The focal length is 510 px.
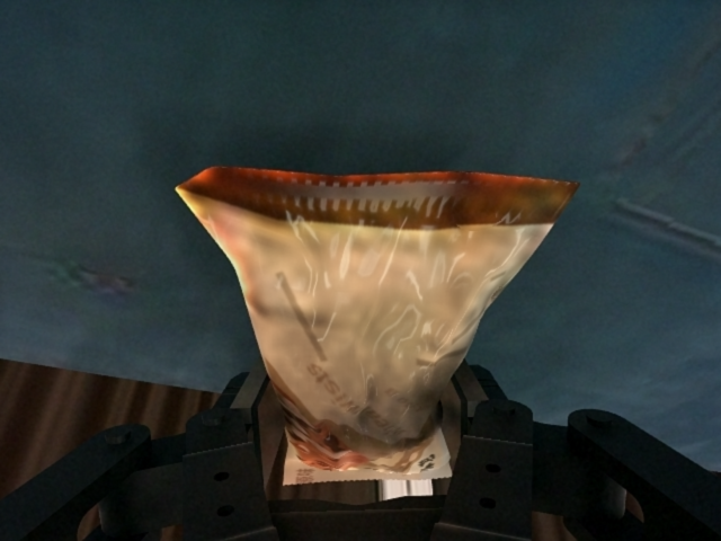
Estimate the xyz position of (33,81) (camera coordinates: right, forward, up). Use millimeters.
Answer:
(-70, 110, 41)

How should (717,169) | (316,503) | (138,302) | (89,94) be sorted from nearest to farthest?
1. (316,503)
2. (89,94)
3. (717,169)
4. (138,302)

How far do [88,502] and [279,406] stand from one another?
0.203ft

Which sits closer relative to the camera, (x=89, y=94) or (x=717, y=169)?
(x=89, y=94)

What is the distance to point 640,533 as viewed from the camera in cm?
10.1

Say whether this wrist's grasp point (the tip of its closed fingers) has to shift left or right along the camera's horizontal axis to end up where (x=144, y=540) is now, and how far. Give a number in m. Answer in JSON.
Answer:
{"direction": "left", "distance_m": 0.044}

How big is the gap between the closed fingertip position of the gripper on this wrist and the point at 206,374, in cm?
9.2

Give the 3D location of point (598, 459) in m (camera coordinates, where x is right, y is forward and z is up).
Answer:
(0.045, 0.097, -0.036)

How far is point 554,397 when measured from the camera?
241 millimetres

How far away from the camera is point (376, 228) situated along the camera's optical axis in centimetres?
10.0

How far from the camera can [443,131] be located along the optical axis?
0.400ft

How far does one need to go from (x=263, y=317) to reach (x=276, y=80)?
2.01 inches

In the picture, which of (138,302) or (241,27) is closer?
(241,27)

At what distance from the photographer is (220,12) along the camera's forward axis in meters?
0.099

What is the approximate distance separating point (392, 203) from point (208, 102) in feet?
0.164

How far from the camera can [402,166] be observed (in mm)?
130

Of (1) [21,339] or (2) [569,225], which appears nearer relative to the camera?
(2) [569,225]

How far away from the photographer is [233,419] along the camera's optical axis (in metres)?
0.112

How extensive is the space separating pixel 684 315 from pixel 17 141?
0.709 feet

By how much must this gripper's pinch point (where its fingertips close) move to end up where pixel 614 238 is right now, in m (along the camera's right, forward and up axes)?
(0.076, 0.001, 0.045)

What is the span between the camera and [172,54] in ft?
0.347

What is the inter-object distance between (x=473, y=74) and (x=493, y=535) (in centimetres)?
8.9

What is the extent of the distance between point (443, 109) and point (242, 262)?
57 mm

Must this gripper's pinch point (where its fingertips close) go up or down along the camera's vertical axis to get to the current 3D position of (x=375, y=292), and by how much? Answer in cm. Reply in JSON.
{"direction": "up", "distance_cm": 3.1}

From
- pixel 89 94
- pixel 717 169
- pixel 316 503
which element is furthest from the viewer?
pixel 717 169

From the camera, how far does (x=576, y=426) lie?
0.340 feet

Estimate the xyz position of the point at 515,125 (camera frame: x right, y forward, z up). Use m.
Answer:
(0.037, 0.121, 0.034)
